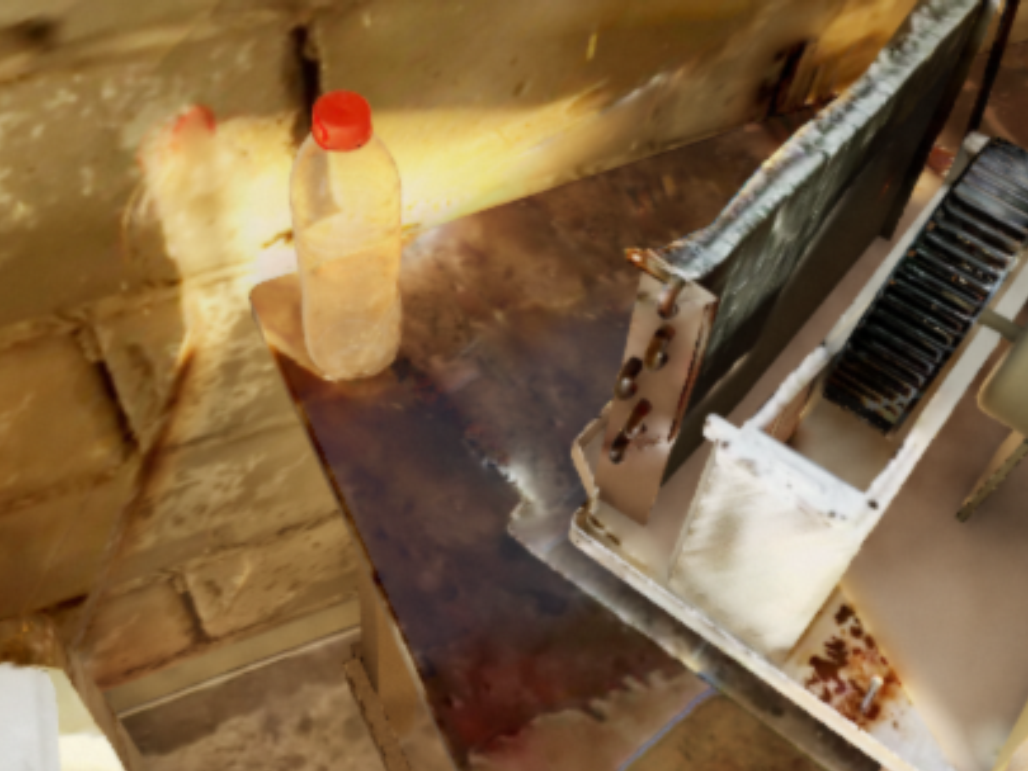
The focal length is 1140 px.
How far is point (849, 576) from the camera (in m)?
0.67
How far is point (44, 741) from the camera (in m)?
0.58
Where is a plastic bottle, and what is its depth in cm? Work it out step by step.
Pixel: (354, 237)
Opposite edges: (297, 256), (400, 256)
Span in pixels = 400 - 297 = 103 px
Actual span ≈ 6.1 cm
Distance = focal length · actual span / span in pixels = 1140 · 6.1 / 103 = 67.5 cm
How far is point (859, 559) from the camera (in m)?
0.68
